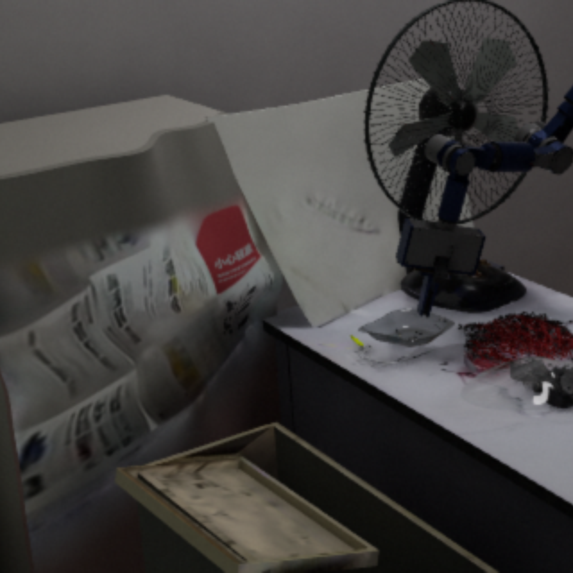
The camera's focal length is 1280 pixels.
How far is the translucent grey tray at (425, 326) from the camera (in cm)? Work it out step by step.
Actual span ≈ 18.3 cm
Edge pixels: (358, 328), (449, 328)
Apparent span = 449 − 358 = 91 px
Depth = focal length × actual span / apparent span = 1280 × 18.3 / 91 = 257.4 cm
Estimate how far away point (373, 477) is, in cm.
250.5
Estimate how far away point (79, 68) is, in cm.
284.5
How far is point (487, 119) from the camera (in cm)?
272.1
